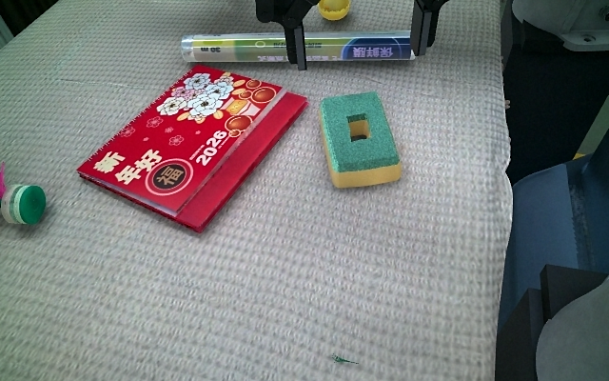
Input: What's the z-distance of the green-yellow sponge near column 363, row 161 from the camera? (Unit: centimetres)
Output: 43.4
Input: distance camera the red desk calendar near column 159, row 172
(Unit: centimetres)
Output: 45.9
Input: how far the colourful shuttlecock near column 29, row 198 from pixel column 327, row 355
(Unit: centimetres)
Output: 32.0
Input: What's the range from the camera to the colourful shuttlecock near column 29, row 198? (Unit: centimetres)
Output: 43.7
Input: What's the distance from my viewpoint to pixel column 356, row 5? (Unit: centimetres)
Output: 68.1
Input: am i right that pixel column 299, row 294 is further from camera than pixel column 126, row 135
True or false?
Output: False.
Input: Need the farther of pixel column 29, row 239 and pixel column 545, row 83 from the camera.
Output: pixel column 545, row 83
Input: Range to pixel column 327, row 355? (Unit: centimetres)
Output: 34.9
